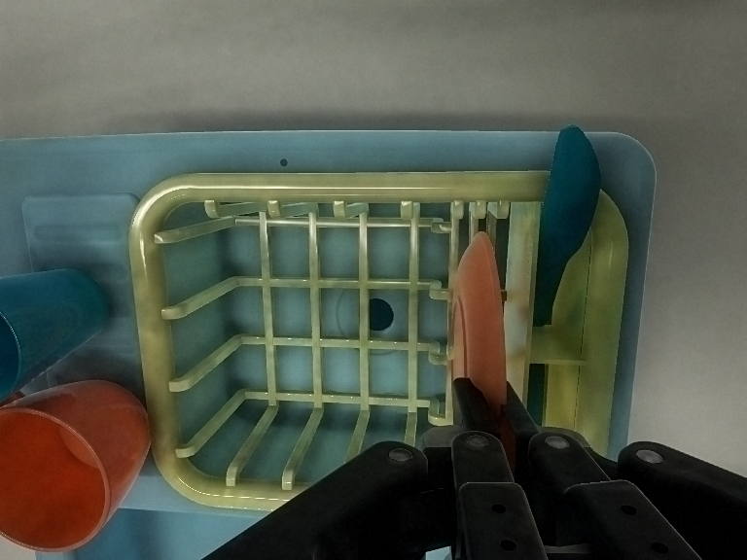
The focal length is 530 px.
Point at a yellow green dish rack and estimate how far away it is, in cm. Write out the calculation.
Pixel: (574, 395)
Endpoints: (139, 342), (618, 339)
Size in the image = √((618 − 139)² + (342 − 339)²) = 479 px
Physical size ≈ 18.3 cm
Depth = focal length × physical size ÷ size in the image = 530 × 18.3 ÷ 479 = 20.2 cm
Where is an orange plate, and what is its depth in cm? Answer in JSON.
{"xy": [475, 305], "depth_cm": 16.2}
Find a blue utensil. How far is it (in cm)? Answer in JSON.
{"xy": [570, 182], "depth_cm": 16.9}
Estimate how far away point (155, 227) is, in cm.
20.4
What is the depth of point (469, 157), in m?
0.189
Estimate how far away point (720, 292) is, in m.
0.284
